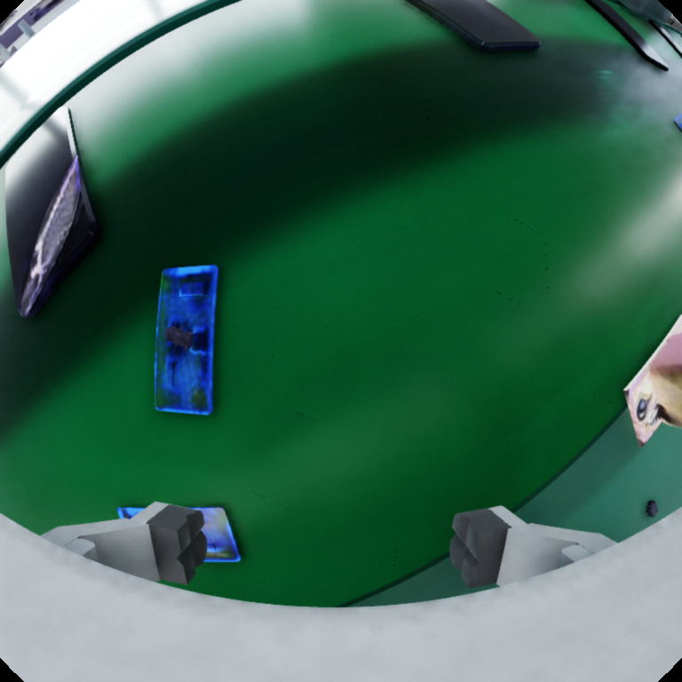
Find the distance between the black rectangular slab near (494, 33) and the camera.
14.0cm
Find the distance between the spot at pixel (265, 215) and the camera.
13.6cm
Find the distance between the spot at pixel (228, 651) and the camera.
2.1cm
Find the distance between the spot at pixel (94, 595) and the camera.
2.3cm
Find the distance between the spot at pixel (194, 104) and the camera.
14.4cm
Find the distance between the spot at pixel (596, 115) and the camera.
14.5cm
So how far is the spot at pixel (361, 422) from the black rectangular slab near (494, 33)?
28.4cm
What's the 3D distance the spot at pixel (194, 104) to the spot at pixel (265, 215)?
10.3cm
